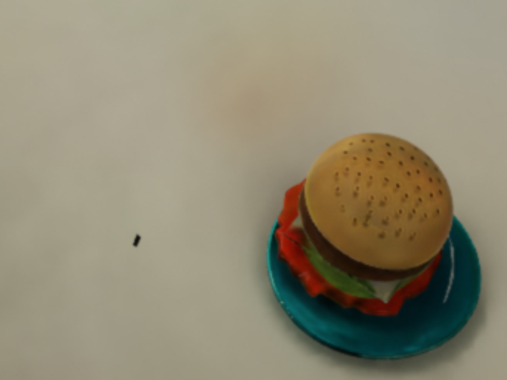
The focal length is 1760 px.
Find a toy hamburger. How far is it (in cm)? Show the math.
Position in the image: (349, 225)
Edge pixels: (338, 304), (391, 136)
Apparent size = sqrt((391 - 338)^2 + (304 - 136)^2) = 176 px
Real size ≈ 7.9 cm
Distance = focal length * real size / apparent size = 1760 * 7.9 / 176 = 79.0 cm
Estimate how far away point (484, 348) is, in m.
0.81
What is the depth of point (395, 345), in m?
0.80
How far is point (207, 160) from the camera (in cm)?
84.7
